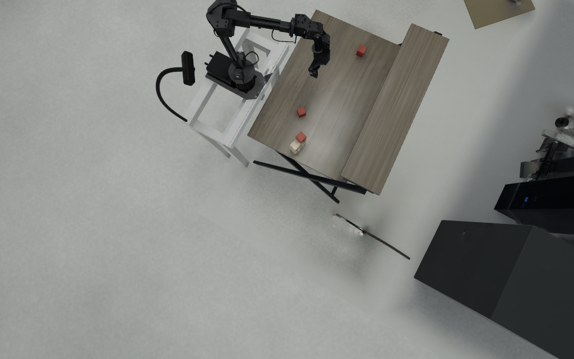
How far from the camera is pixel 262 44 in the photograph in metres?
1.170

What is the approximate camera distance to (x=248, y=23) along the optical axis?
0.732 m

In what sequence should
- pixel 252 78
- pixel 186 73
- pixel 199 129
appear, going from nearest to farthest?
pixel 186 73 < pixel 252 78 < pixel 199 129

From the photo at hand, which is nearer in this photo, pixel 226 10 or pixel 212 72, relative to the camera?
pixel 226 10

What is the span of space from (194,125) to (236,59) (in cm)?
36.0

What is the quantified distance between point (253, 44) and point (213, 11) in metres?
0.494

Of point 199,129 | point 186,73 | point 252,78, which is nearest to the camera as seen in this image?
point 186,73

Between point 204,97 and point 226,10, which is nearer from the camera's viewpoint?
point 226,10

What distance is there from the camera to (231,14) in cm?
71.9

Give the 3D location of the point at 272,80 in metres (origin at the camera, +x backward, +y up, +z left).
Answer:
(-1.448, 0.548, 0.079)

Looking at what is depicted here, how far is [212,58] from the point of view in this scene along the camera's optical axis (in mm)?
1065

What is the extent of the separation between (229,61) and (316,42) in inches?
17.38

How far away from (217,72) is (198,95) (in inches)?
5.07

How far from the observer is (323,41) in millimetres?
777

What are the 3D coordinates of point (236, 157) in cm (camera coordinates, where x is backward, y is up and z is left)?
(-144.2, 12.2, 28.0)

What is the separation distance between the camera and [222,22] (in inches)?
28.14

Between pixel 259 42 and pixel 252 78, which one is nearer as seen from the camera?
pixel 252 78

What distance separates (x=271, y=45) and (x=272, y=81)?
297 mm

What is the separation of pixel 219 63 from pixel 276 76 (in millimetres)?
407

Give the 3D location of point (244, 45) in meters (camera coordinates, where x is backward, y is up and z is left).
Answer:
(-1.248, 0.638, 0.205)

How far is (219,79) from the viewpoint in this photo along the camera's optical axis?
1.094 m

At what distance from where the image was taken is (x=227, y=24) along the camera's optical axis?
712 millimetres

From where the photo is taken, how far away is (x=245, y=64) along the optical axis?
1018 millimetres
